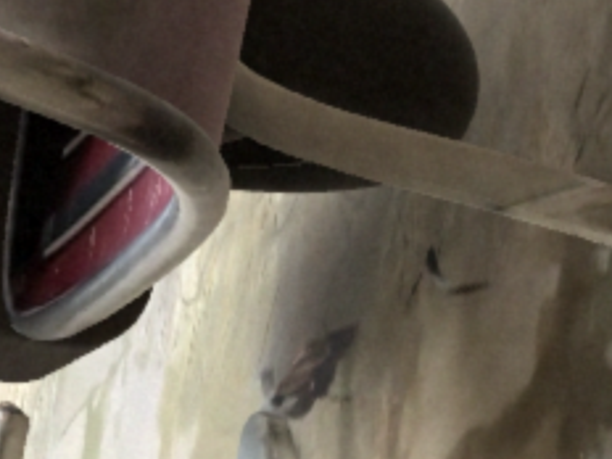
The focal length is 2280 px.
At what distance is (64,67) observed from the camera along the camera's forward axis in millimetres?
497

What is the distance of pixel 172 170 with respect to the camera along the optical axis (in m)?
0.55

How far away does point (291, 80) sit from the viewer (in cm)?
124.1

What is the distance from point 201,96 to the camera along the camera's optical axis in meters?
0.56

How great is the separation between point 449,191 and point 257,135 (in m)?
0.07

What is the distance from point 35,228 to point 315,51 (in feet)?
0.85

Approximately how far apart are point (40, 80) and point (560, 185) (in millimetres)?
328

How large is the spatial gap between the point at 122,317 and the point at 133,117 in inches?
25.56

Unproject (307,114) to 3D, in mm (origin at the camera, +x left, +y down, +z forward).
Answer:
(-1, -40, 798)

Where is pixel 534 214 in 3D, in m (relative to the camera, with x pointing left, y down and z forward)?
(-0.079, -0.005, 0.790)

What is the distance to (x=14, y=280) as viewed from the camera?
3.359 ft

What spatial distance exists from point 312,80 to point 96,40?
2.428ft

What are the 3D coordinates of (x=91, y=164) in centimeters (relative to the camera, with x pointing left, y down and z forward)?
(8.5, -2.5, 92.4)

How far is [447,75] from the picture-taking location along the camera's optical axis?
4.268ft

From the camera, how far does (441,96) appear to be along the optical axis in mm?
1307

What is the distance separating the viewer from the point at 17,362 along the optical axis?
1.27 m

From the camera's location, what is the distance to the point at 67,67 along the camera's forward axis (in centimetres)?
49.7
